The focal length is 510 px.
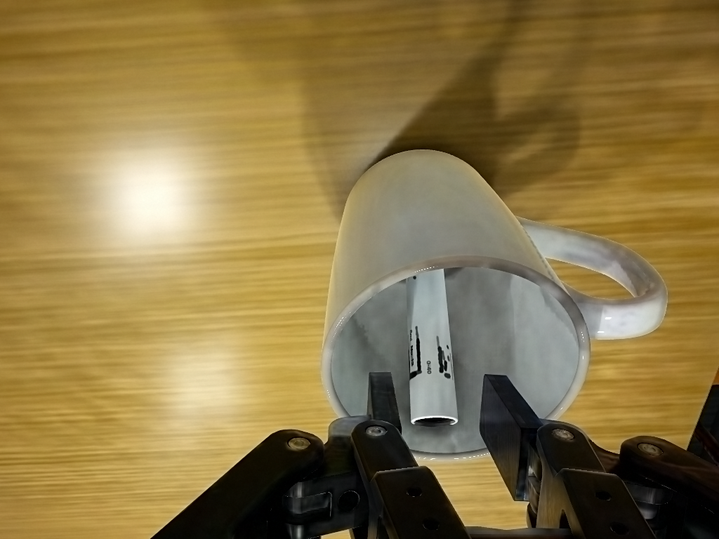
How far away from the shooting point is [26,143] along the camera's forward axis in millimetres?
256

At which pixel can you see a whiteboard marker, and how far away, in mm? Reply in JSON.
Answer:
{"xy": [421, 326], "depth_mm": 209}

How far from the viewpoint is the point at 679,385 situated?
1.130 ft

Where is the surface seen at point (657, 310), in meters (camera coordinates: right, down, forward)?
(0.105, 0.014, 0.180)

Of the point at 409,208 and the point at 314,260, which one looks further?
the point at 314,260

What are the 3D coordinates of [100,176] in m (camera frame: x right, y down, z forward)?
(-0.134, -0.048, 0.265)

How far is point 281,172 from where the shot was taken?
0.870 feet

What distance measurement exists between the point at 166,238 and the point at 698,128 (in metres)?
0.282

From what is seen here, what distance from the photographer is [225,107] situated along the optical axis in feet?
0.813

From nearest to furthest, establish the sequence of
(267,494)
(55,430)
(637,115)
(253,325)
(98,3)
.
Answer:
1. (267,494)
2. (98,3)
3. (637,115)
4. (253,325)
5. (55,430)

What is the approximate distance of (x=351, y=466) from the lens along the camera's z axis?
119mm

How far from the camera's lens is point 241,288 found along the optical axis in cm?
30.1

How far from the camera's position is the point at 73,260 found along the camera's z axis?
29.1 centimetres

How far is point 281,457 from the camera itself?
11.1cm

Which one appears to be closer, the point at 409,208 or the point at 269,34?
the point at 409,208

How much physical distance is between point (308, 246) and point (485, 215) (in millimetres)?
130

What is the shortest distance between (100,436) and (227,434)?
9.0 centimetres

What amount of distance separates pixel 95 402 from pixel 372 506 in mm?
309
